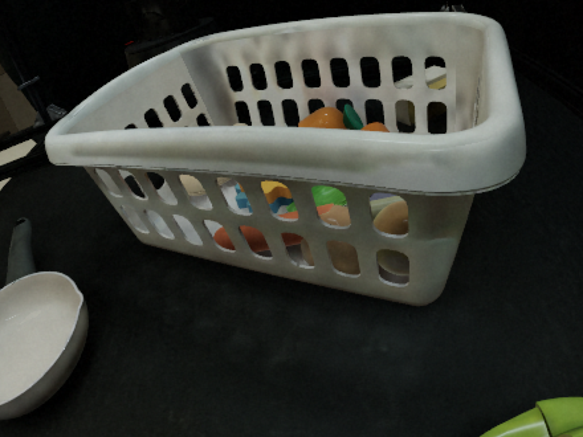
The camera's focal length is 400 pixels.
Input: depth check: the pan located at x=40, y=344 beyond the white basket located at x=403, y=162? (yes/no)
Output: yes
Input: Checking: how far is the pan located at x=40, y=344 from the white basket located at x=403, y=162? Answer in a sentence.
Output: I'd say 254 mm.
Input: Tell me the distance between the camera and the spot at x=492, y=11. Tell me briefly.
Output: Around 466 mm.
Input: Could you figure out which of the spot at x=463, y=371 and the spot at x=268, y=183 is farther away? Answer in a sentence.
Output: The spot at x=268, y=183 is the farther one.
